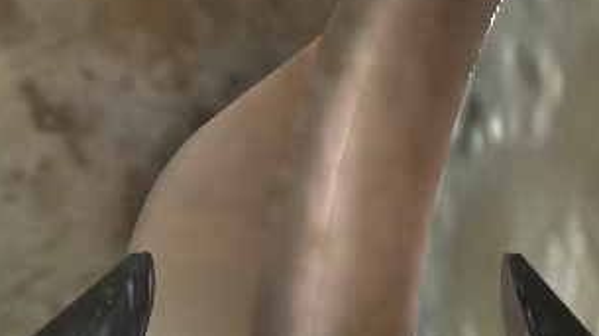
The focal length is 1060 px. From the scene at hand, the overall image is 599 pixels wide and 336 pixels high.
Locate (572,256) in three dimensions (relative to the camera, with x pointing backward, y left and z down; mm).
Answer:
(-181, -47, 15)

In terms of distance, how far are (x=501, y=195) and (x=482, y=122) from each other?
13mm

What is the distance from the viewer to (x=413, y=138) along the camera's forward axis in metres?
0.132

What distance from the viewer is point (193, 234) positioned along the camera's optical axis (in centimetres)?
25.7

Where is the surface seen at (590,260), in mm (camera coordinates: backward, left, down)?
(-183, -51, 16)

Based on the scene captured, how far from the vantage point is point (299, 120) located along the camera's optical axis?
135mm

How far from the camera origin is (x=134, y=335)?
5.14 inches

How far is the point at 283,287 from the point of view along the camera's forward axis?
0.415 feet

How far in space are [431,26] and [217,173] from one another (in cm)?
13.0

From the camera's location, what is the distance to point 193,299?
243 mm

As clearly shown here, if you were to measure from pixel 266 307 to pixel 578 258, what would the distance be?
74 mm

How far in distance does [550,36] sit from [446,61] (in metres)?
0.053

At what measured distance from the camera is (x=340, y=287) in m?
0.126

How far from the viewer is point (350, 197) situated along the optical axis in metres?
0.128

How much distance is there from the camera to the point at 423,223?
0.132 metres

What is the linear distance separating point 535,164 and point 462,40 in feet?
0.158

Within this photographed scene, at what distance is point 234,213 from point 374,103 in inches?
3.91

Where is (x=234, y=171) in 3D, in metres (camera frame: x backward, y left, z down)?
(-0.239, 0.014, 0.001)
